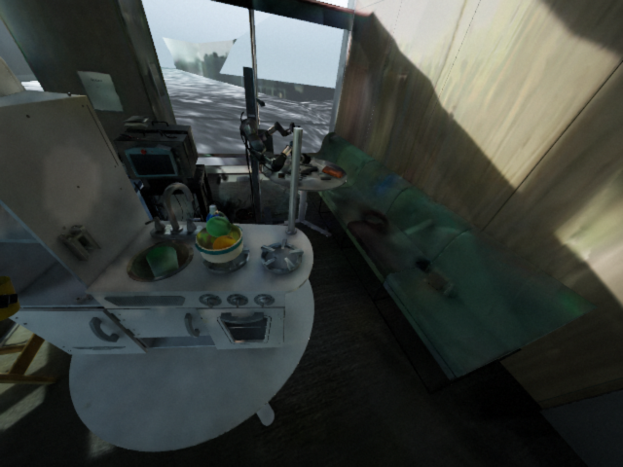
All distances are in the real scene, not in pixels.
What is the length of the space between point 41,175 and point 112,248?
0.765 ft

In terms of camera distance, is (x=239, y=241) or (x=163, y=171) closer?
(x=239, y=241)

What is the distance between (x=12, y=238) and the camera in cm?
40.0

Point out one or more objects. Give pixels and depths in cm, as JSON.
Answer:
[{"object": "white bowl", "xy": [208, 252], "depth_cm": 53.3}]

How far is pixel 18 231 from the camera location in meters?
0.418

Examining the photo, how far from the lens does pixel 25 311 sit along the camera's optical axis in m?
0.531

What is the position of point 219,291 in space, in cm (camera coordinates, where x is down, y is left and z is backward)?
(15.5, 24.6, -53.2)

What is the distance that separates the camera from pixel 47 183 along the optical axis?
1.341 feet

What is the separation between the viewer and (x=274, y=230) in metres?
0.754

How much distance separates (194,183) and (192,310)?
164.3 cm

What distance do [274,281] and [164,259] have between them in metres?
0.329

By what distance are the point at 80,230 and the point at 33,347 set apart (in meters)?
1.587

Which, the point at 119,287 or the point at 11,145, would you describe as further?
the point at 119,287

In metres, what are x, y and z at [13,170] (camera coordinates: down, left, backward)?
(-0.113, 0.538, -0.358)

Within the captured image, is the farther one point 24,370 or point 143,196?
point 143,196

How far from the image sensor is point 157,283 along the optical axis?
0.530 meters

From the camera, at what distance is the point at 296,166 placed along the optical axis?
0.592 metres

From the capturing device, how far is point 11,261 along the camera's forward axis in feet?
1.769
